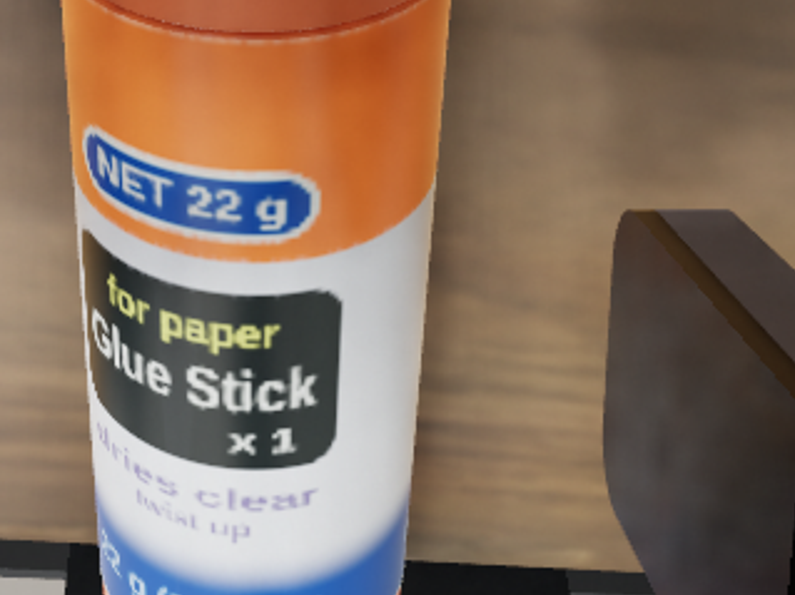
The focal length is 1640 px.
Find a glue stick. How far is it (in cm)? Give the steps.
Location: (280, 389)
Edge pixels: (82, 287), (426, 296)
Size in pixels = √((426 − 82)² + (296 − 287)²) = 344 px
True size ≈ 2.6 cm
Distance from the camera = focal length × true size ÷ size in pixels = 1640 × 2.6 ÷ 344 = 12.4 cm
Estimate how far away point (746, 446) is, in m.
0.086
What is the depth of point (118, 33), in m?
0.107
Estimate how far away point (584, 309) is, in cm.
15.1
